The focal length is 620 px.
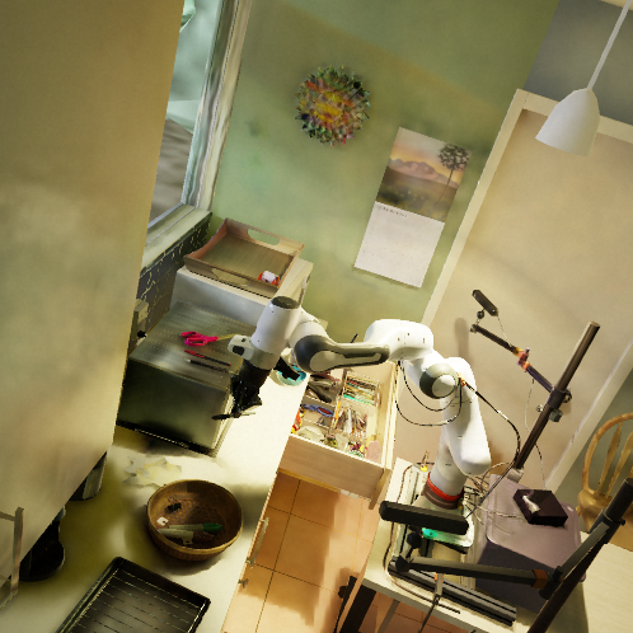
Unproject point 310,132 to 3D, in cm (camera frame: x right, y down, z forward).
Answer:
(-2.3, -74.3, 252.9)

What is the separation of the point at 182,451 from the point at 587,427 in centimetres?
193.5

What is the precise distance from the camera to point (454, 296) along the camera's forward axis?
2.751 meters

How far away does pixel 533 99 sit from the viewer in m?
2.346

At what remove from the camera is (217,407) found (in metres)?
1.805

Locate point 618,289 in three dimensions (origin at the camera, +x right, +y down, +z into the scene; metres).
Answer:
(1.259, -0.114, 2.612)

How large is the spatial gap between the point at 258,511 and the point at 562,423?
1.759m

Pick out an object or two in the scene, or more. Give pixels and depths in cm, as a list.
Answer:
- brown tray (224, 248): 249.8 cm
- crumpled paper (146, 468): 175.3 cm
- round brown container (215, 509): 170.0 cm
- wooden chair (590, 498): 273.4 cm

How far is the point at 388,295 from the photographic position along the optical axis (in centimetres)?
278.6

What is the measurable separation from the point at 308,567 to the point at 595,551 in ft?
5.123

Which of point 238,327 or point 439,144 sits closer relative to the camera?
point 238,327

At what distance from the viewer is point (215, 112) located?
8.414 ft

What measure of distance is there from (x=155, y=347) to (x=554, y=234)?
1.674m

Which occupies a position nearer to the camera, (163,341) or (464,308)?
(163,341)

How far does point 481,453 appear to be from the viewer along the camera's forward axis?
5.967 ft

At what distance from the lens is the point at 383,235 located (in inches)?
104.75

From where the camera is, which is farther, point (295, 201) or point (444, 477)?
point (295, 201)

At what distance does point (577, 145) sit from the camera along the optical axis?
1.569 m
